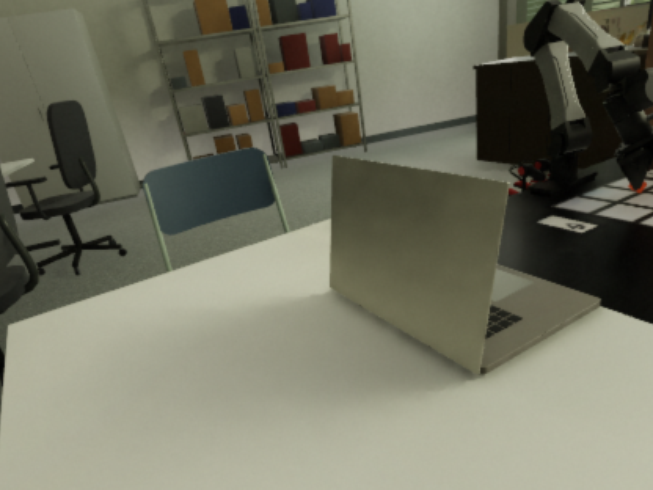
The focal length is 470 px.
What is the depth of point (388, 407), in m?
0.56
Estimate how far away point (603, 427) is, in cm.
48.4
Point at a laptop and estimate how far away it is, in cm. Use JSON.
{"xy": [459, 299], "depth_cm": 57.7}
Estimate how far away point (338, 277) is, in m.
0.82
